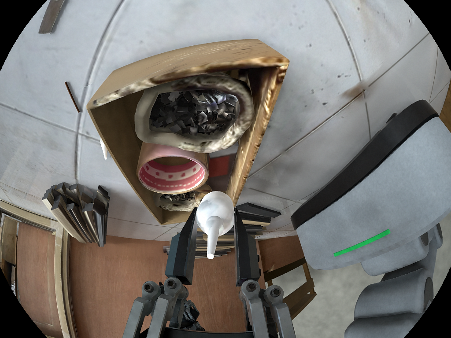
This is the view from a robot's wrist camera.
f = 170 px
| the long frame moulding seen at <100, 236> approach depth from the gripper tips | 8.0 centimeters |
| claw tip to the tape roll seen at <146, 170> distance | 12.4 centimeters |
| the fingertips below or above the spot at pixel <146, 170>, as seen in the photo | Below |
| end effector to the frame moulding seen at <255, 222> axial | 23.4 centimeters |
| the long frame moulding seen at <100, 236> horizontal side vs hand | Left |
